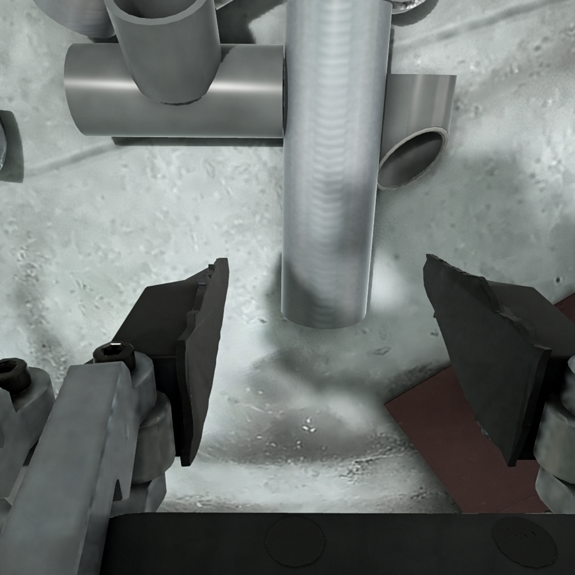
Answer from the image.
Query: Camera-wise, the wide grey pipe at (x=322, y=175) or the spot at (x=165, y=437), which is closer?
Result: The spot at (x=165, y=437) is nearer the lens.
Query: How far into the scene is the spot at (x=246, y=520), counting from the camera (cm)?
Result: 4.4 centimetres or so.
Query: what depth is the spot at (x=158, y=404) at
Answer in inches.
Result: Roughly 2.8 inches from the viewpoint.
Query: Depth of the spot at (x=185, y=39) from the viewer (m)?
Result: 0.124 metres from the camera.
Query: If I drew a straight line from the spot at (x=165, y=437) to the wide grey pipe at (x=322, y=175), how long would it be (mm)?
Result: It's about 99 millimetres.
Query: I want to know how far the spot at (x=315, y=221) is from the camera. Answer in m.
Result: It's roughly 0.154 metres from the lens.
